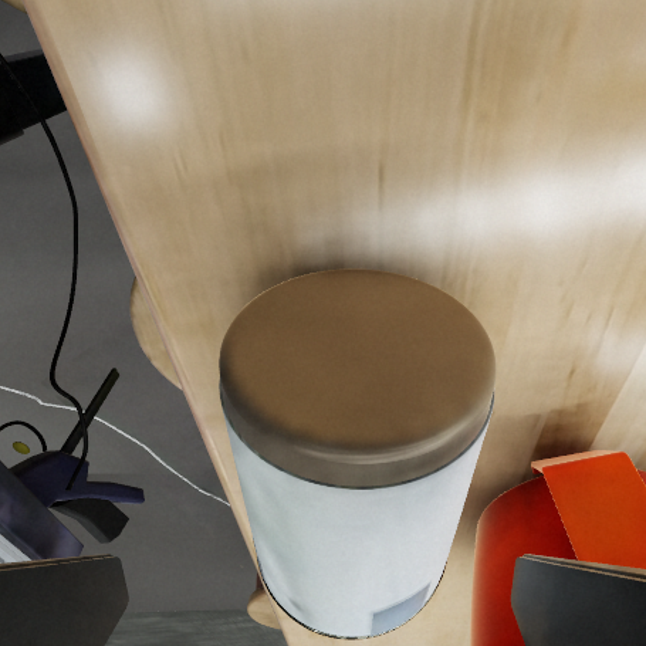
<question>Along the viewing direction, how far away is the cylinder at [325, 460] in meters?</question>
<answer>0.080 m.</answer>
<question>Which object has the greater depth, point [286, 472] or point [527, 541]?</question>
<answer>Point [527, 541].</answer>
<question>Is point [337, 508] more than 0.2 m from where the picture was taken? Return a boolean.</question>
<answer>False</answer>
<question>distance point [246, 459] and the cylinder at [325, 460]
(in meters)</question>
<answer>0.024 m.</answer>
<question>Can you measure point [337, 508] to point [261, 335] in meters?</question>
<answer>0.043 m.</answer>
